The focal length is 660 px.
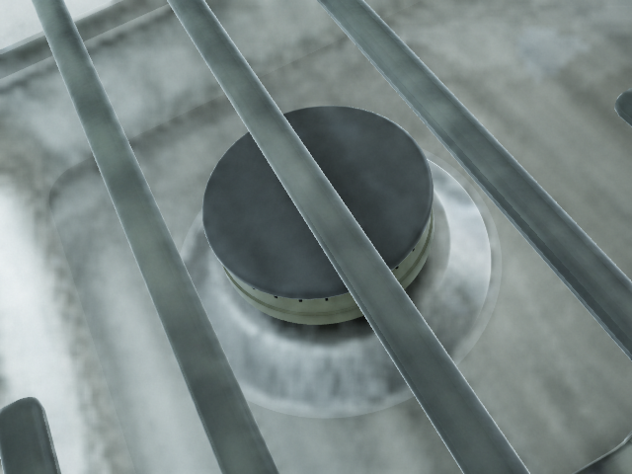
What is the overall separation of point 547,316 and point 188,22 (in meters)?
0.13

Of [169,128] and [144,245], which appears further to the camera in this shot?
[169,128]

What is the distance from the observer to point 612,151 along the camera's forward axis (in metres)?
0.21

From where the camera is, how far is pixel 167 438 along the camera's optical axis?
18.2 centimetres

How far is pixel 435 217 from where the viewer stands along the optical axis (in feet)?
0.64

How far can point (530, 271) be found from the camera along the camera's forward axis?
192 millimetres

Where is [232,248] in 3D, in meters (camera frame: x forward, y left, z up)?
(0.170, 0.021, -0.003)

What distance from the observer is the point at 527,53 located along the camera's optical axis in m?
0.24

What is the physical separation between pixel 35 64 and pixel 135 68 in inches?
1.43

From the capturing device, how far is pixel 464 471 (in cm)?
10.5

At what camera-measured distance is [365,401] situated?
0.586 ft

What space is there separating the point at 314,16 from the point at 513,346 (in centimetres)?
15.1

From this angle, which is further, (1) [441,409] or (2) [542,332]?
(2) [542,332]

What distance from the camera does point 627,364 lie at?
17.3cm

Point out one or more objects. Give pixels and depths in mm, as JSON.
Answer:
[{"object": "hob grate", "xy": [386, 310], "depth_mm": 121}]

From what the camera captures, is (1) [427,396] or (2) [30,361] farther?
(2) [30,361]

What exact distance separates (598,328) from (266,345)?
0.09 m

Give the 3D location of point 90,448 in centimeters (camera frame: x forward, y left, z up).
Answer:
(18.0, 6.1, -5.7)
